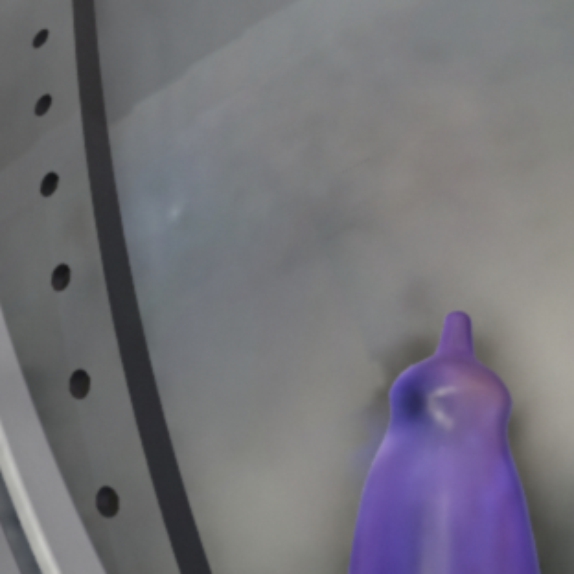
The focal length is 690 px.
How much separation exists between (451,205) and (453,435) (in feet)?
0.166

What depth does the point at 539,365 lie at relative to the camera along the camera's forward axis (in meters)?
0.114

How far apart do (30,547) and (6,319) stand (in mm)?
56

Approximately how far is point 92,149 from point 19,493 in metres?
0.084

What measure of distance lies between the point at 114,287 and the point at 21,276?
0.029m

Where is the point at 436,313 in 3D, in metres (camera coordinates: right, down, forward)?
(0.028, 0.005, 0.125)

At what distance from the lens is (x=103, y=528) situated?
0.134 metres

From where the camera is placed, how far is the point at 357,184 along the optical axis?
13.9 centimetres

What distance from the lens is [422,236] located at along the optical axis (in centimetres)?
13.0

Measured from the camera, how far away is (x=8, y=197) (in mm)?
171

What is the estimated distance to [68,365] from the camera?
14.8 cm

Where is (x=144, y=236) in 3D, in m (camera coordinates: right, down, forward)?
(-0.034, -0.011, 0.161)

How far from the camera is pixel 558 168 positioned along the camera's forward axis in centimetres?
12.1

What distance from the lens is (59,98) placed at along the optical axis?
17.2 cm

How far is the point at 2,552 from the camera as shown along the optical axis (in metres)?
0.111

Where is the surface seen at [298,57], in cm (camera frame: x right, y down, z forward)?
(0.2, -5.3, 15.5)
